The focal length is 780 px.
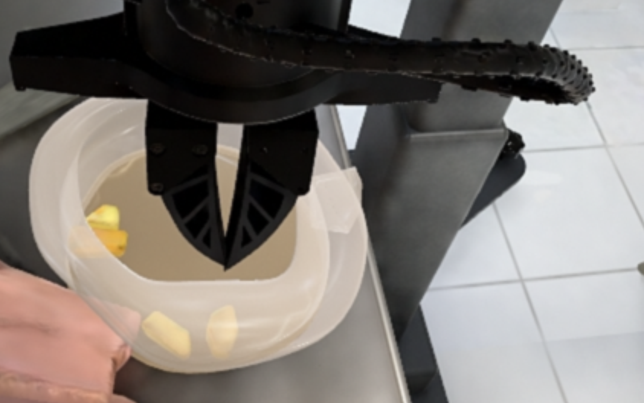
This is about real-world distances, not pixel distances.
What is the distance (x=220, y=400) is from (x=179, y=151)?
144mm

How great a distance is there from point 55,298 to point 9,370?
0.045 meters

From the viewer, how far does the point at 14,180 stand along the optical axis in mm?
421

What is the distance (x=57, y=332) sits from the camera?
1.115 ft

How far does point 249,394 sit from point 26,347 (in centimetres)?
10.7

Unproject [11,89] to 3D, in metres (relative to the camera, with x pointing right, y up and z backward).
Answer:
(-0.180, 0.065, -0.445)

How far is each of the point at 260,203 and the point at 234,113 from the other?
0.071 metres

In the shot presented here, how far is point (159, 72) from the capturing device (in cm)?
24.6

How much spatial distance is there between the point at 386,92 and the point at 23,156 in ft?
0.803

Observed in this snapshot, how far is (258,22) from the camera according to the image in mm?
228

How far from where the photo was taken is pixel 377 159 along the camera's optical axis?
0.866 meters

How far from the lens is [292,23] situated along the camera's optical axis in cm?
23.3

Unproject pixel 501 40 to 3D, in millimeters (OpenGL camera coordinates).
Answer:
(158, 142, -703)

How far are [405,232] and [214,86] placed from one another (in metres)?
0.700

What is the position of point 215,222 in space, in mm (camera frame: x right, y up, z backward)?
(-43, -8, -314)

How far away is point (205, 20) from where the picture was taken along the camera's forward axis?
0.155m

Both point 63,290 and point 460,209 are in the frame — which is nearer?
point 63,290

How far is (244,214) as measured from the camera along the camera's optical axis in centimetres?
31.2

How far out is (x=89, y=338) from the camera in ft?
1.122
